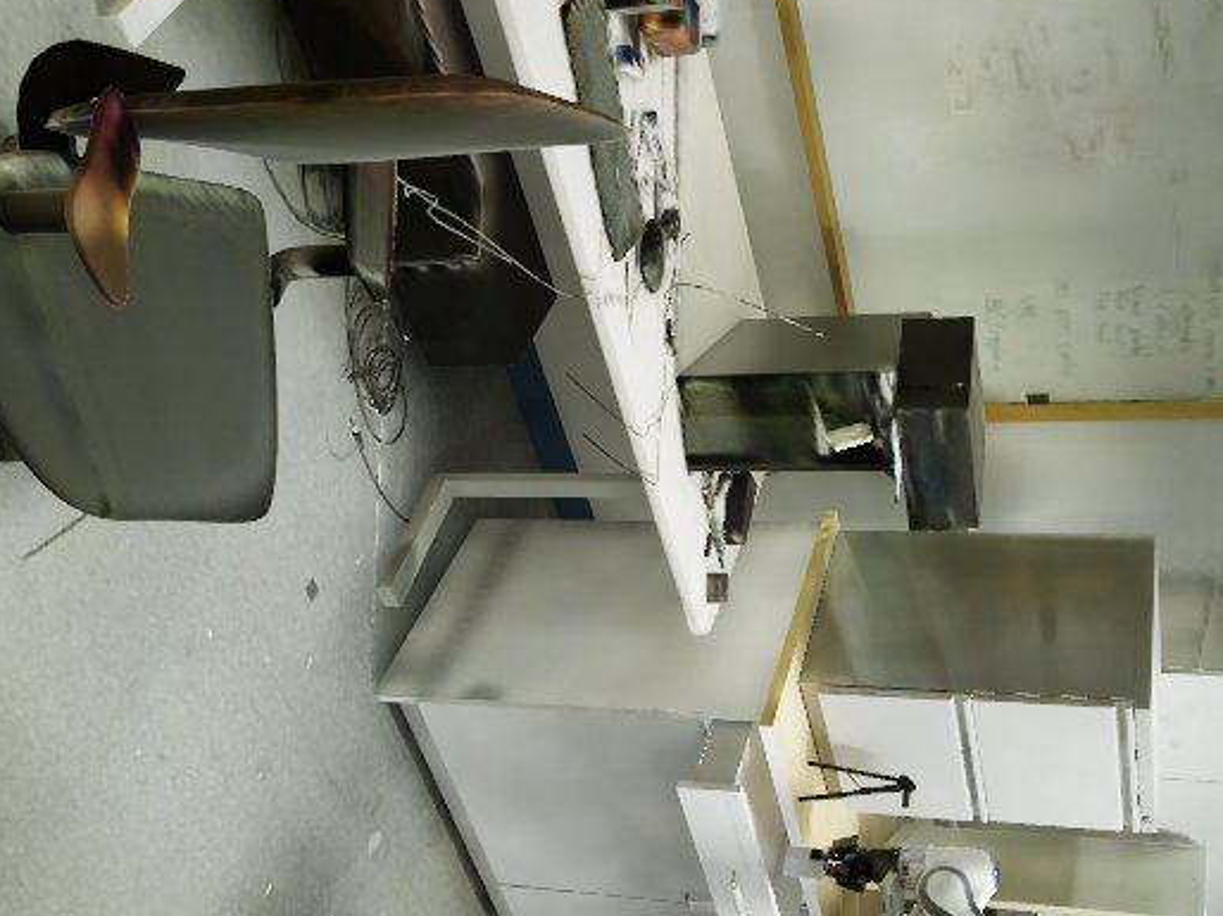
Prompt: I'm curious how long the black box located at (950, 419) is. (Unit: centimeters)
Response: 41

Prompt: How far away from the viewer does the white cupboard located at (1212, 729) sit? (Unit: centimeters)
Response: 342

